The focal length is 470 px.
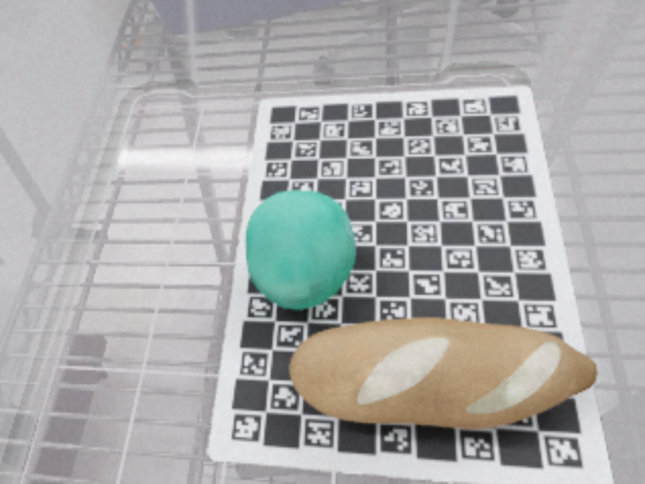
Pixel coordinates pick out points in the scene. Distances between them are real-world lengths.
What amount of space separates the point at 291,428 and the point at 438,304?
0.12 m

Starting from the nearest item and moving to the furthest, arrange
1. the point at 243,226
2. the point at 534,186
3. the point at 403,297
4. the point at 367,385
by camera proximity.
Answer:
the point at 367,385 < the point at 403,297 < the point at 243,226 < the point at 534,186

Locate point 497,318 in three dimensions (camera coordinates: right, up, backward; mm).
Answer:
(100, -47, -295)

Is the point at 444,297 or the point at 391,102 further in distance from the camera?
the point at 391,102

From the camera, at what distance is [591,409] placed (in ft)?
0.85

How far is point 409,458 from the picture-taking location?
9.34 inches

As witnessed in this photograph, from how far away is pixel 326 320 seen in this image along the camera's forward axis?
292 millimetres

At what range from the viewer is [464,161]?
378mm

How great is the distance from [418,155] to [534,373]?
0.20 meters

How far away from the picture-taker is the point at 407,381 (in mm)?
211

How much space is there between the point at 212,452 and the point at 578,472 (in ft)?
0.60

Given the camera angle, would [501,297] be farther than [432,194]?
No

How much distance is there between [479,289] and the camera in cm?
30.8

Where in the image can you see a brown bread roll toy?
(456,383)

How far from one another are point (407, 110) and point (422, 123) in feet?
0.06

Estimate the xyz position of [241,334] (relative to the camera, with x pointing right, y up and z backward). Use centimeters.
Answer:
(-4.8, -5.5, -28.3)

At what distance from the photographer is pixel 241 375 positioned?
10.44 inches

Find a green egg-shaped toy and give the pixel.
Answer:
(289, 238)

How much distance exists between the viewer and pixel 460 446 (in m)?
0.24
